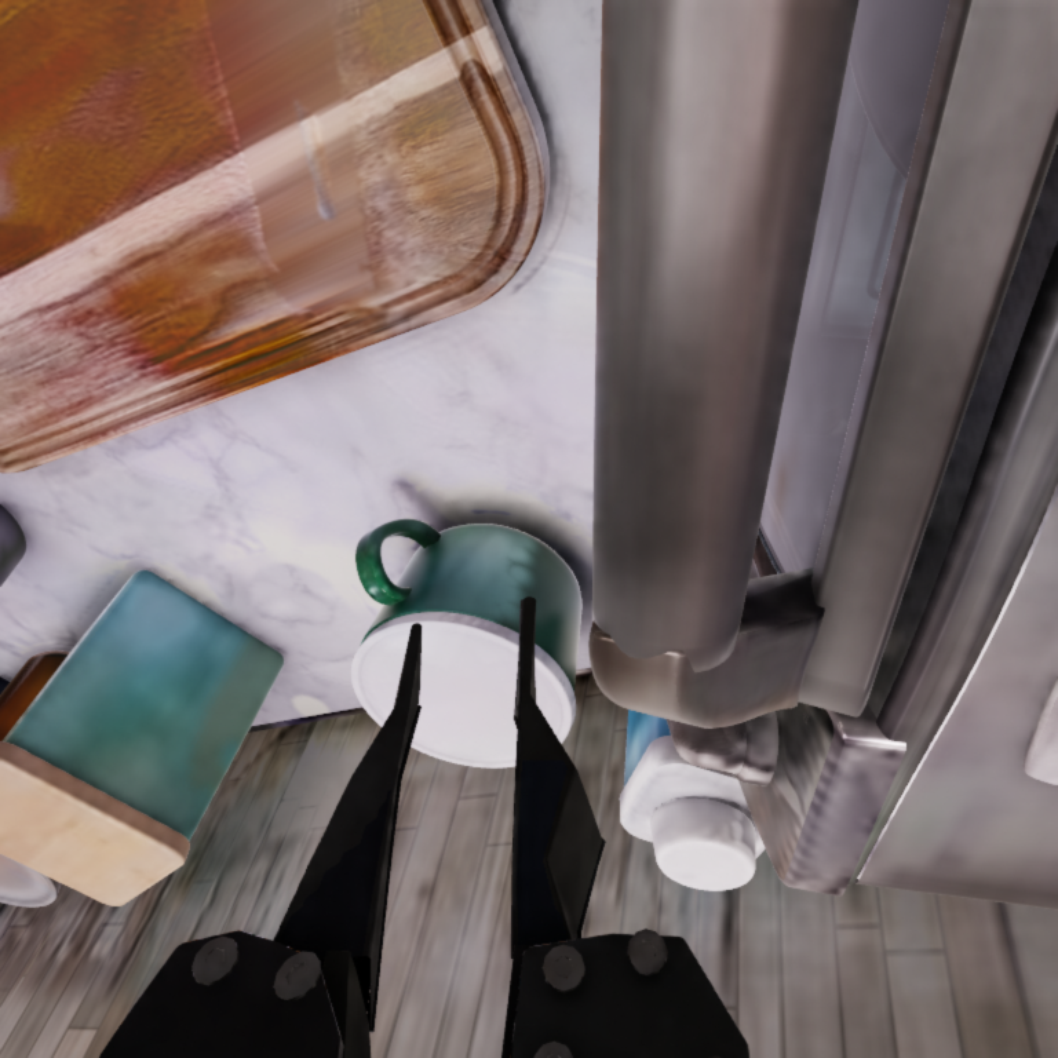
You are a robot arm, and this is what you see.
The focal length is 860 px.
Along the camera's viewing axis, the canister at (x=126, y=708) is 484 millimeters out.
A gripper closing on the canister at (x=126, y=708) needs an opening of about 110 millimeters.
